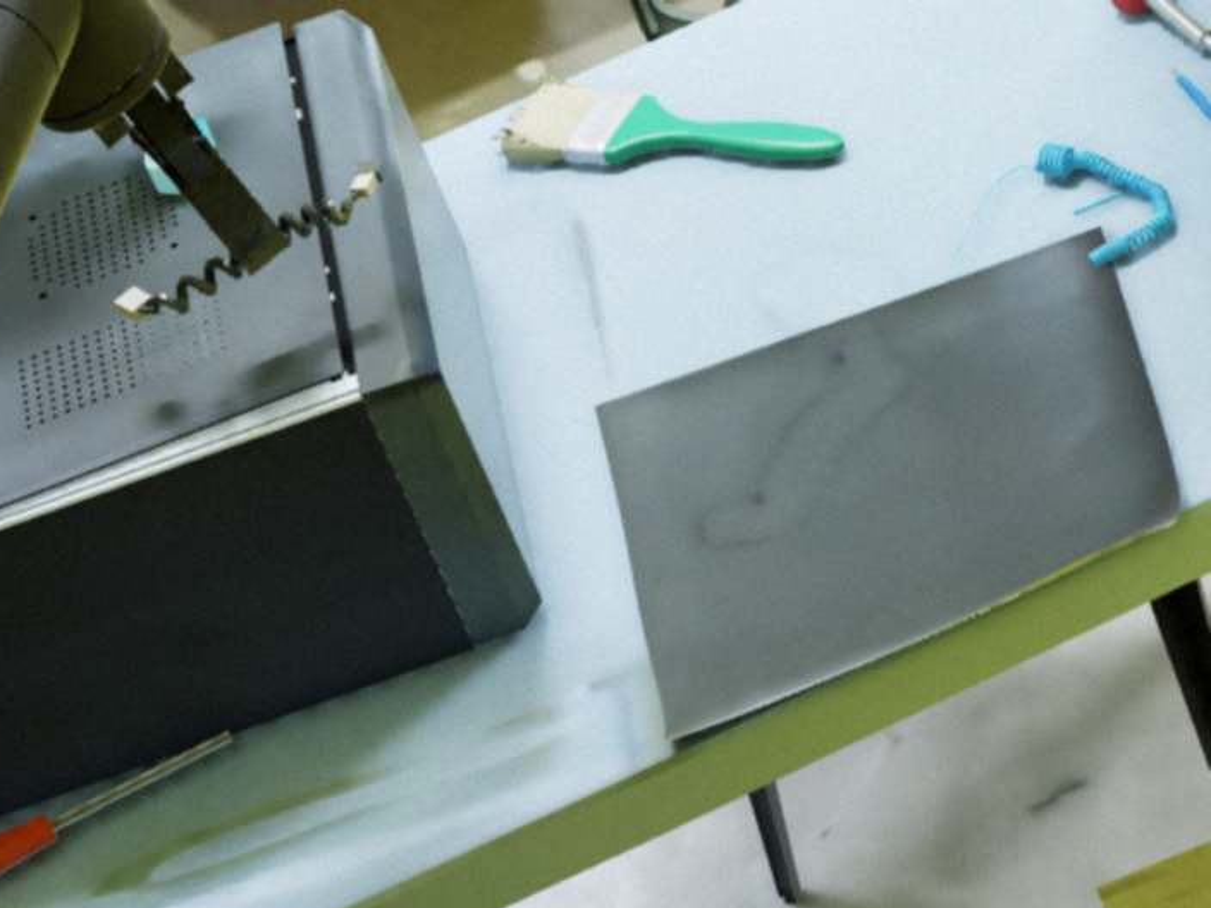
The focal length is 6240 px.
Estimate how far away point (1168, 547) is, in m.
3.018
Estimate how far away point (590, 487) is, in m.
3.187
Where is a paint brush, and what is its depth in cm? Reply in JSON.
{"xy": [604, 119], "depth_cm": 341.1}
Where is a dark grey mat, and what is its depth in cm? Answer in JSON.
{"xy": [958, 439], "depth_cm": 310.6}
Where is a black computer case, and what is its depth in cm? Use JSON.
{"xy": [377, 499], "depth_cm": 305.9}
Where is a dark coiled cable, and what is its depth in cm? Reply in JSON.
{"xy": [360, 186], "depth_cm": 306.4}
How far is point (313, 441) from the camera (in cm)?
303.5
